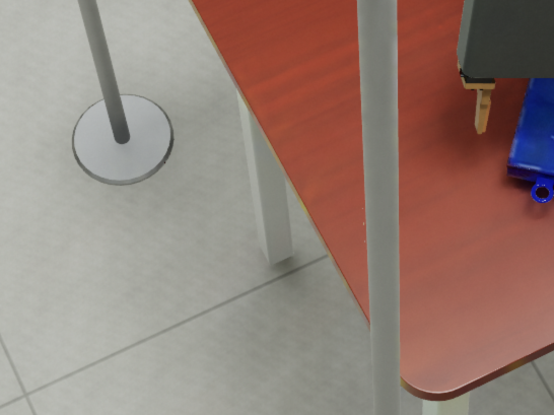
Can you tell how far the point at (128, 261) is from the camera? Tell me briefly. Approximately 2.74 meters.
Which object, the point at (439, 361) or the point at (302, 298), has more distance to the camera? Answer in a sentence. It's the point at (302, 298).
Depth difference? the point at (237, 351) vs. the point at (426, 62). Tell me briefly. Looks like 0.68 meters.
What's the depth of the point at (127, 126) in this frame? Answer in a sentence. It's 2.78 meters away.
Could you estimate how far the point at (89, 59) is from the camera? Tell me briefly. Close to 2.88 meters.
